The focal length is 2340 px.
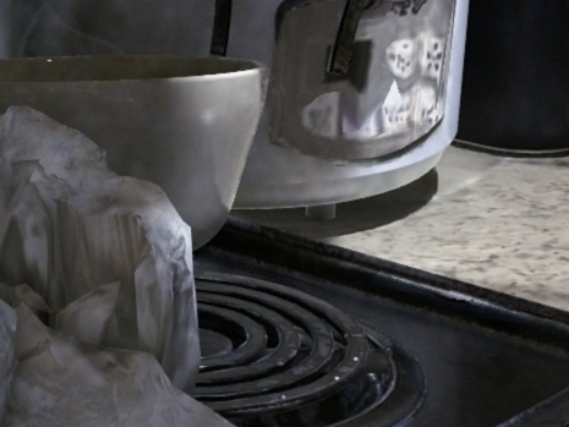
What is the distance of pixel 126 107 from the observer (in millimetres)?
915

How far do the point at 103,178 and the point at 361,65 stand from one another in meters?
0.355

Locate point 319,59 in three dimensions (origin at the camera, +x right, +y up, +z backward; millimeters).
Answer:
(17, 75, -1146)

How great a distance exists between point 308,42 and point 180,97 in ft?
0.746

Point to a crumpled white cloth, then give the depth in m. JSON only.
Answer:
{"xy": [29, 351], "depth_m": 0.788}

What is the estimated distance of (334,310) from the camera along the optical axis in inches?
36.77

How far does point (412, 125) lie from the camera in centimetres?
119.2

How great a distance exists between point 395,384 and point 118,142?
14.5 cm

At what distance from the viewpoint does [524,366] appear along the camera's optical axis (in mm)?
928

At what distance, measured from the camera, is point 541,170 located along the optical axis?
1.339 meters

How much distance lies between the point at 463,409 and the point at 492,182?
441mm

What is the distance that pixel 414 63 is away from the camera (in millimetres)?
1180

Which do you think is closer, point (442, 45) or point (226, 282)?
point (226, 282)

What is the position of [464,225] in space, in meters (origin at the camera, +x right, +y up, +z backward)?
(0.094, -0.006, -1.232)

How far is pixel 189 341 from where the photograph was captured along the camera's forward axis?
79.0 centimetres

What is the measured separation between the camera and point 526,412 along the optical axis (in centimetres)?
85.3

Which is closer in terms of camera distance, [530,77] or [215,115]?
[215,115]

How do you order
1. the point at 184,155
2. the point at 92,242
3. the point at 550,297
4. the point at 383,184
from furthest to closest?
the point at 383,184, the point at 550,297, the point at 184,155, the point at 92,242
